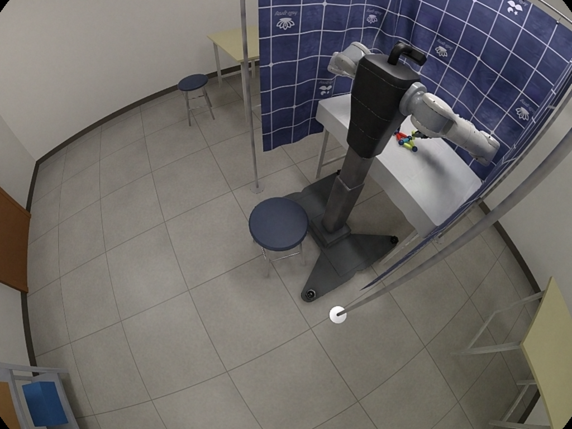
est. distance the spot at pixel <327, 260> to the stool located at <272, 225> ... 55 centimeters
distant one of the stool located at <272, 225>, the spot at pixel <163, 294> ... The spot at pixel <163, 294>
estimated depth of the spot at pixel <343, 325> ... 142 centimeters
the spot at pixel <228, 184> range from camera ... 194 centimeters
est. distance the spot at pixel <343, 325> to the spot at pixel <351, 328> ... 5 centimeters
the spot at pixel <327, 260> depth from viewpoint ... 159 centimeters
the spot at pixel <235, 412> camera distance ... 111 centimeters
